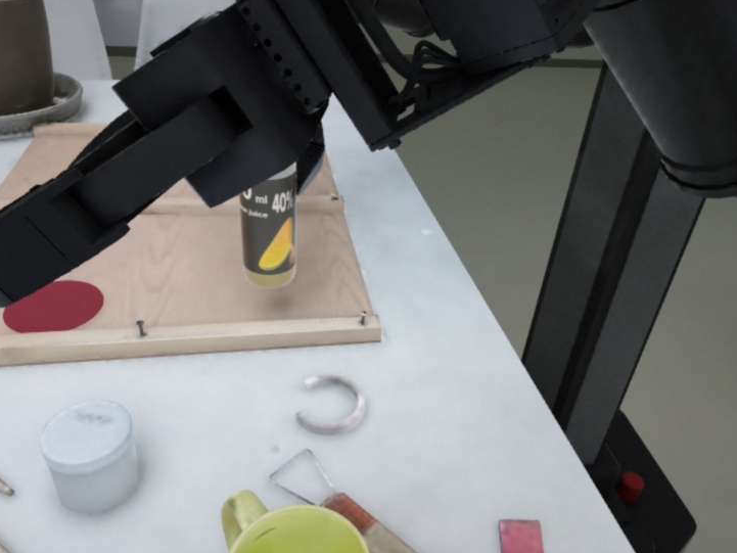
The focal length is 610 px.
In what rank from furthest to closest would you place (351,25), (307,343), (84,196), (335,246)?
(335,246)
(307,343)
(351,25)
(84,196)

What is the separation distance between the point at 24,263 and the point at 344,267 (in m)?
0.534

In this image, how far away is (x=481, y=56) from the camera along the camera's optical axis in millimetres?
218

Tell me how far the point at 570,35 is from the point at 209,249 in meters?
0.609

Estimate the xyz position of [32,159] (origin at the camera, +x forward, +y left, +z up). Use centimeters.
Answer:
(91.4, 49.7, 17.3)

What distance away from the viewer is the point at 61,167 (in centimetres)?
90.2

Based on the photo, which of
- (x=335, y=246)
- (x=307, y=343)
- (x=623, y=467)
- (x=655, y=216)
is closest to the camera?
(x=307, y=343)

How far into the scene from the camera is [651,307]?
2.500 feet

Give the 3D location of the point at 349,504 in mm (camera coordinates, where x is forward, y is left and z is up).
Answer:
(464, 14, -171)

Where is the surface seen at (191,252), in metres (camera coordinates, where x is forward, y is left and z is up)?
(0.739, 0.212, 0.029)

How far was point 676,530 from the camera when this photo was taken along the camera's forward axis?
0.973 meters

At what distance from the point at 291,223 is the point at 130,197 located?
376mm

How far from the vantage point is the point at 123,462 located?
446 millimetres

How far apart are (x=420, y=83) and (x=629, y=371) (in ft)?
2.326

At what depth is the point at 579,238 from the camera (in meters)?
0.784

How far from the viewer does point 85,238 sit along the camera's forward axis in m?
0.208

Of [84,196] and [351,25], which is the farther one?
[351,25]

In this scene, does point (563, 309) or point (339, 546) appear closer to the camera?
point (339, 546)

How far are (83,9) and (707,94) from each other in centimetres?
198.3

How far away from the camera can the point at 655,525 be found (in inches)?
38.44

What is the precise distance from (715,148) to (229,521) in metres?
0.361

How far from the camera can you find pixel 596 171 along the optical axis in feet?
2.418
